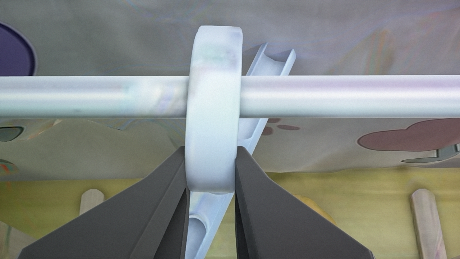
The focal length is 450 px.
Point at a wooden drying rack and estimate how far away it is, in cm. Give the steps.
Position in the image: (414, 96)
Edge pixels: (349, 75), (349, 117)
Size in pixels = 117 - 75 = 42 px
Physical size ~ 1.3 cm
Depth = focal length * physical size / size in pixels = 450 * 1.3 / 42 = 13.9 cm
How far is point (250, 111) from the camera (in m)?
0.132
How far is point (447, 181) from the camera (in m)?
0.589
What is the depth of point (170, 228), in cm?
13.1
